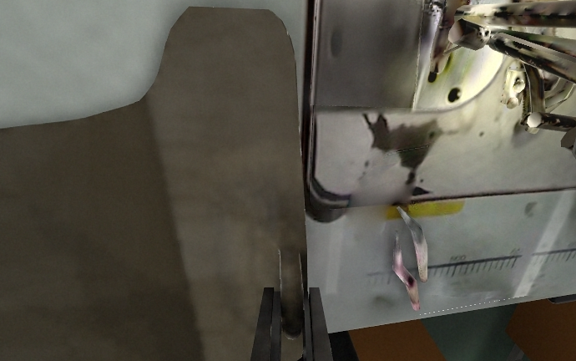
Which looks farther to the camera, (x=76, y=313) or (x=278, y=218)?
(x=76, y=313)

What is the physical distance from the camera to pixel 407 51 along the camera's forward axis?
5.42 inches

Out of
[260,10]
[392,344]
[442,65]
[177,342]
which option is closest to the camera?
[260,10]

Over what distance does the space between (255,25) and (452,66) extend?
0.341 ft

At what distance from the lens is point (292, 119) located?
107 millimetres

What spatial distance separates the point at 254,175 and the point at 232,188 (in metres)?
0.01

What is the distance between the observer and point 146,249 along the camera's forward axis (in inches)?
6.33

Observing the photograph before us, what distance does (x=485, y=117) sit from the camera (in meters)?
0.16

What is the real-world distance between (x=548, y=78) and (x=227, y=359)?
0.25 meters

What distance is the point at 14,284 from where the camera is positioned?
158 millimetres

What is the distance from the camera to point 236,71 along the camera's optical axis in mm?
106

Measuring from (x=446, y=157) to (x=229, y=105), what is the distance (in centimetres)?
12.7

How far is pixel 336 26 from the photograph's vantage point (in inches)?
5.02

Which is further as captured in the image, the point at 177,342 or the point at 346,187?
the point at 177,342

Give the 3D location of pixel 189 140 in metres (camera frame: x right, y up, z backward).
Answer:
(-0.042, 0.017, -0.128)

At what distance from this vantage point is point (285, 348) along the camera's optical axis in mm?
168

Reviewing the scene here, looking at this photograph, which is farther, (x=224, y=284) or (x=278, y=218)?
(x=224, y=284)

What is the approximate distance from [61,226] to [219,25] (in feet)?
0.41

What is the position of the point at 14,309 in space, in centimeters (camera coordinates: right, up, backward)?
(-14.8, -7.0, -16.5)

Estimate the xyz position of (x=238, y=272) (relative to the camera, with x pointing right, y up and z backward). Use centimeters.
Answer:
(-2.5, -4.6, -15.2)

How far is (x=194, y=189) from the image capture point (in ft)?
0.46

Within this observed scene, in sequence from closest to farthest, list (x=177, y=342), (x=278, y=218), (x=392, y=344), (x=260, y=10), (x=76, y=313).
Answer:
(x=260, y=10) → (x=278, y=218) → (x=76, y=313) → (x=177, y=342) → (x=392, y=344)

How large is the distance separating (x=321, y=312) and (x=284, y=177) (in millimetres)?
53
